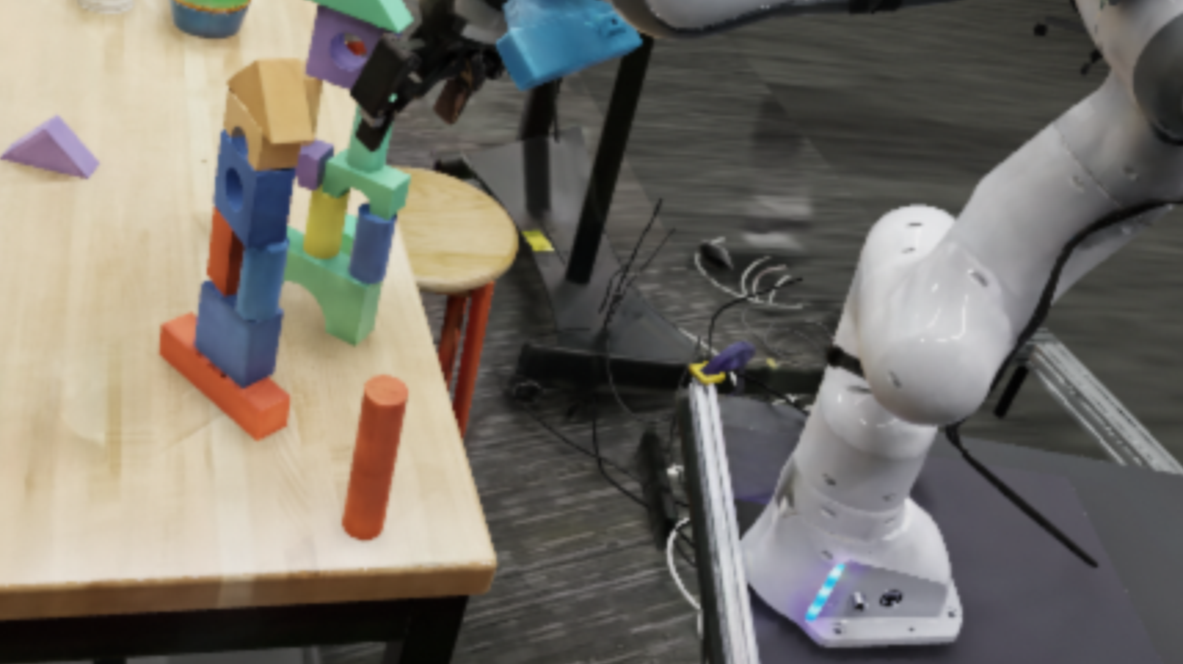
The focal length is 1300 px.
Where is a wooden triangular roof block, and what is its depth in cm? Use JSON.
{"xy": [282, 81], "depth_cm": 105.8}
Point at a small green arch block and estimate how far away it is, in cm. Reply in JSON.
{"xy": [340, 180], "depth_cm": 126.5}
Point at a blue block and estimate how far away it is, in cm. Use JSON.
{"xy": [224, 340], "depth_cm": 118.3}
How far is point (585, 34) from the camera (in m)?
0.905
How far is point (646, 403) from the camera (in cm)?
288.5
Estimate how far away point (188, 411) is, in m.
1.201
